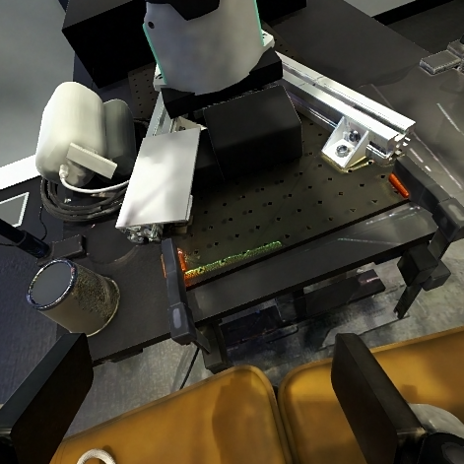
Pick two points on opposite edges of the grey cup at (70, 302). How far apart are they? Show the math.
True size ≈ 6.1 cm
Edge pixels: (60, 325), (86, 268)
Size in pixels = sqrt((86 - 60)^2 + (325 - 268)^2) = 63 px
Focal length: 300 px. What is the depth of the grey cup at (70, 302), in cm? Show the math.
Distance from the camera = focal length * true size / size in pixels = 300 * 6.1 / 63 = 29.0 cm
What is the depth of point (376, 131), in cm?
32.4
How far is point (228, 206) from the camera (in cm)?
37.0
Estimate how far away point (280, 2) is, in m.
0.605
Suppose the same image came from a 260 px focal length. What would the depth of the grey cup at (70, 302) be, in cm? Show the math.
Distance from the camera = focal length * true size / size in pixels = 260 * 6.1 / 63 = 25.2 cm
